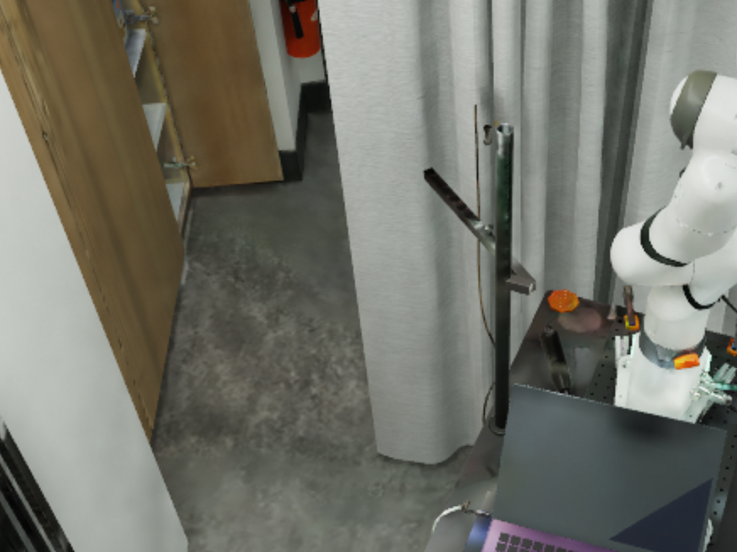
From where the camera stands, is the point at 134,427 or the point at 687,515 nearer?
the point at 687,515

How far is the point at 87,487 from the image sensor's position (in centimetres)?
206.9

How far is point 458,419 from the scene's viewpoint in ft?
9.695

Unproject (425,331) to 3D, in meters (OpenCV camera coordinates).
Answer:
(0.140, 0.137, 2.626)

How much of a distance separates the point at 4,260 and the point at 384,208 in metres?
0.903

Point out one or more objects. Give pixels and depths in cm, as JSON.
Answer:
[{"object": "wooden cabinet door", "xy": [71, 105], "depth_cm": 253.1}]

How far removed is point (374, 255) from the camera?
2.489 metres

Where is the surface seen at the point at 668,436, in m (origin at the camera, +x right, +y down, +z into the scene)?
(0.470, 0.252, 1.664)

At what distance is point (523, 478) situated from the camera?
175.8 centimetres

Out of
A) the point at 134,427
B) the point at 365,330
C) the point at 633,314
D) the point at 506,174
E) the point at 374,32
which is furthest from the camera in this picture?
the point at 365,330

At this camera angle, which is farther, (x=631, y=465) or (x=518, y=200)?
(x=518, y=200)

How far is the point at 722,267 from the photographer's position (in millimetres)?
1778

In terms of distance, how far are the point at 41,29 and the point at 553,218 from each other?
4.034ft

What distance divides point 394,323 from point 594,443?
0.983 metres

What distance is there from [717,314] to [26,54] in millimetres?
1716

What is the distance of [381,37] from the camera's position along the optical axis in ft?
6.810

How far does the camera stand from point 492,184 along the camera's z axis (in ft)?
7.903

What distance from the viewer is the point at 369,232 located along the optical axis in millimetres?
2442
